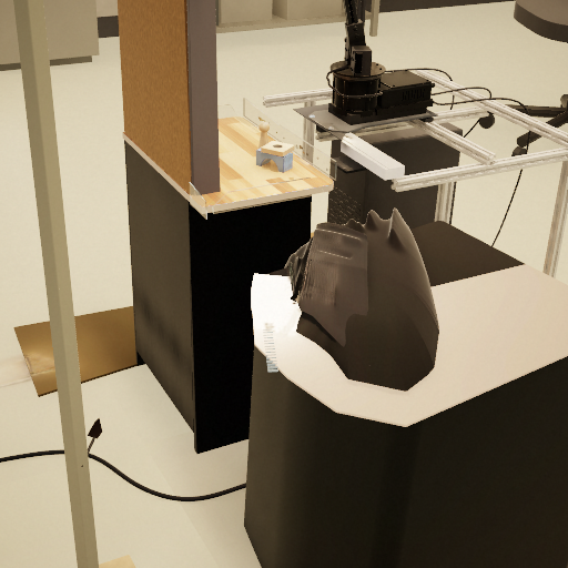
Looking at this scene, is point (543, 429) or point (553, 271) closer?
point (543, 429)

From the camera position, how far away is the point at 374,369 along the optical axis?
1170 mm

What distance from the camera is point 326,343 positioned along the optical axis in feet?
4.029

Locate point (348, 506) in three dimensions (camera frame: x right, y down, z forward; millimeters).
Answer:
(86, 296, 1245)

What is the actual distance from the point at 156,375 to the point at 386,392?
0.885 meters

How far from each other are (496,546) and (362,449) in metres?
0.321

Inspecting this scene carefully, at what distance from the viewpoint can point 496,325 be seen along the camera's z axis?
1299 mm

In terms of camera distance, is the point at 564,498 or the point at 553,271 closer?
the point at 564,498

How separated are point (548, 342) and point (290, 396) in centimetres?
36.3

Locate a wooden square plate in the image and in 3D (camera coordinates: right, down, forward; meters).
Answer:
[279, 148], at (-0.009, -0.240, 1.650)

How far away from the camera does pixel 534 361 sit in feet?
4.009

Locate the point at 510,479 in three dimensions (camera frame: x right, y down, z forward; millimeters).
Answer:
(317, 274, 1308)

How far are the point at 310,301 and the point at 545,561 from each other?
594mm

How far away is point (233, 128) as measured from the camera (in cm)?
185.1

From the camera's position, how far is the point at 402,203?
6.890ft

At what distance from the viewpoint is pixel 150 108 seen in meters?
1.646

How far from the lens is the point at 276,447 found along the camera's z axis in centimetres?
140.5

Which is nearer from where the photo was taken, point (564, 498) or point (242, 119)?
point (564, 498)
